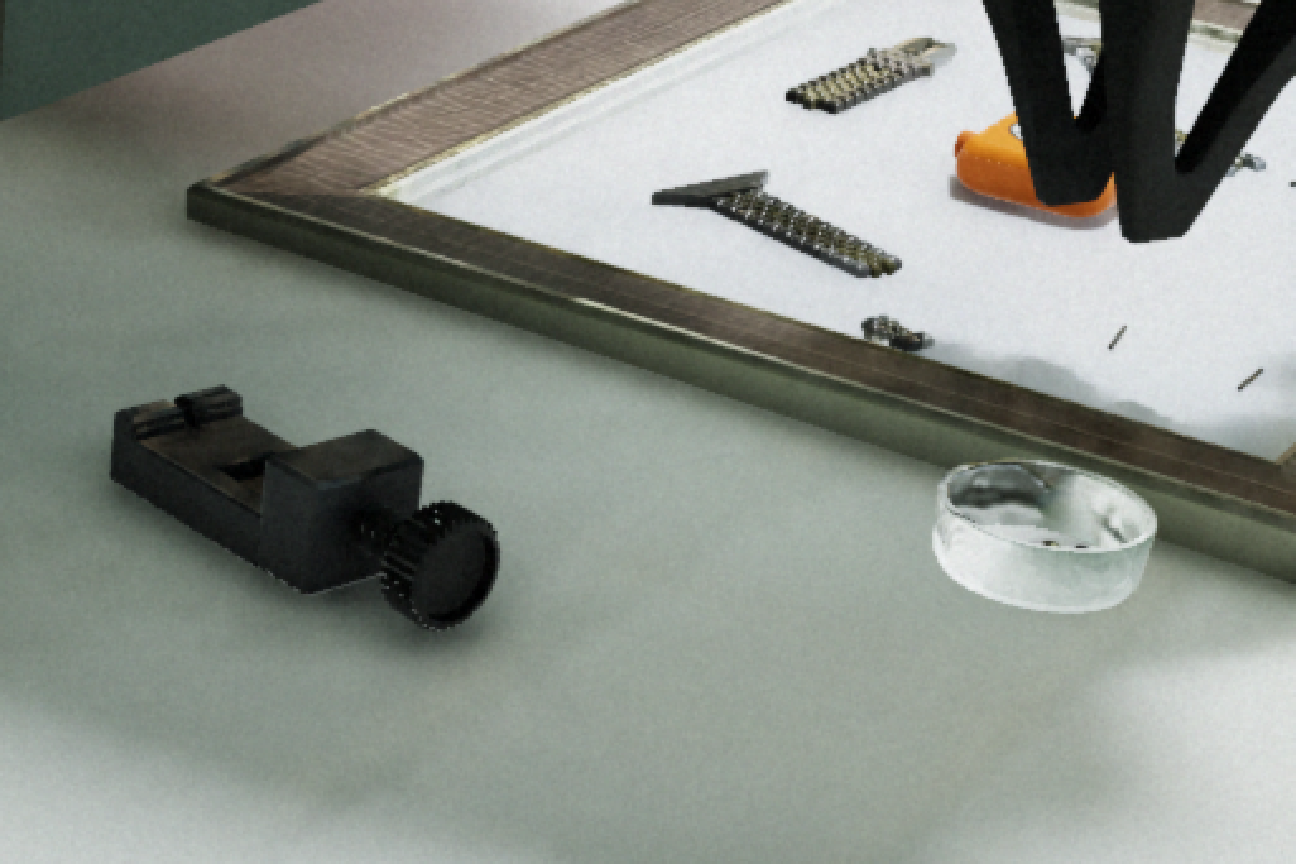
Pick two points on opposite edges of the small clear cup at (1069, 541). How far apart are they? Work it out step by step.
Actual size ~ 3.7 cm
Edge pixels: (934, 514), (1149, 557)
Size in the image = sqrt((1149 - 934)**2 + (557 - 514)**2) = 219 px
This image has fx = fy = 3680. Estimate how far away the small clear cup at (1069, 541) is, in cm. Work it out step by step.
Distance from the camera = focal length * actual size / size in the image = 3680 * 3.7 / 219 = 62.2 cm
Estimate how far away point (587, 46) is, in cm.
86.7
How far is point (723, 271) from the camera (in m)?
0.754
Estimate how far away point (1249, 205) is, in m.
0.814
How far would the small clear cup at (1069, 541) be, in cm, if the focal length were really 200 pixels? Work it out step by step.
Distance from the camera = focal length * actual size / size in the image = 200 * 3.7 / 219 = 3.4 cm
